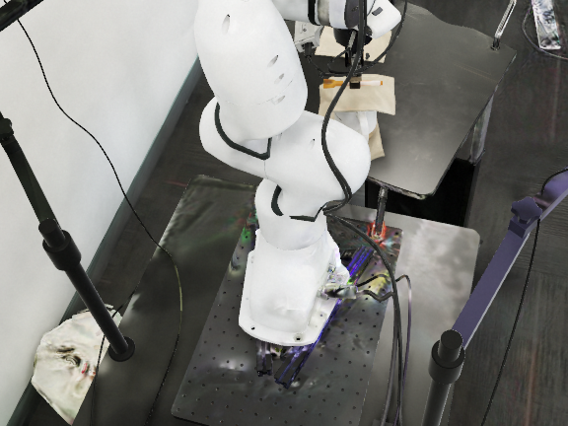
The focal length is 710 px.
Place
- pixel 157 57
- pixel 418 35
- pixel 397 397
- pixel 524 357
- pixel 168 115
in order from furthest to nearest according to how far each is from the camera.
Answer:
pixel 168 115 → pixel 157 57 → pixel 524 357 → pixel 418 35 → pixel 397 397

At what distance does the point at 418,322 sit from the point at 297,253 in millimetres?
276

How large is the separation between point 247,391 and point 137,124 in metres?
1.601

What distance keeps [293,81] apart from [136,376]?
2.144ft

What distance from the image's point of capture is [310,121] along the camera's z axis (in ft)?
3.149

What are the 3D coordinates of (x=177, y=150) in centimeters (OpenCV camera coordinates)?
(-42.3, -25.0, 284.9)

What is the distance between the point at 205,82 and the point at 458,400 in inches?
66.77

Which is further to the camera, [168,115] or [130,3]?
[168,115]

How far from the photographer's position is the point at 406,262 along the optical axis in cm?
132.6

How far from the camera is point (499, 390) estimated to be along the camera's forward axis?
217.3 cm

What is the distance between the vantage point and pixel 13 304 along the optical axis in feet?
6.647

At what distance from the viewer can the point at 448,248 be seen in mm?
1337

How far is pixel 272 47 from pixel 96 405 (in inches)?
29.08

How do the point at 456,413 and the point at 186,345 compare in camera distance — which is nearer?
the point at 186,345

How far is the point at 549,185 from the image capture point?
95.9 centimetres

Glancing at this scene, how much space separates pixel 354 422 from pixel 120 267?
1.565m

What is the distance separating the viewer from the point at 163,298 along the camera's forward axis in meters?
1.320

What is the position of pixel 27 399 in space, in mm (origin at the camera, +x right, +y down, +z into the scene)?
(-781, 569, 2185)

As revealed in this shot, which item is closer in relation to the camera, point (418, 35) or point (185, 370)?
point (185, 370)

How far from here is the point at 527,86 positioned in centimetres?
292.4

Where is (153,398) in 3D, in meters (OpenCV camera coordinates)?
(-0.220, 0.314, 1.206)

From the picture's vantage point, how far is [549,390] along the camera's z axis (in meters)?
2.161

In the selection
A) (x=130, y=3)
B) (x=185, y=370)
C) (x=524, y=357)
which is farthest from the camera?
(x=130, y=3)
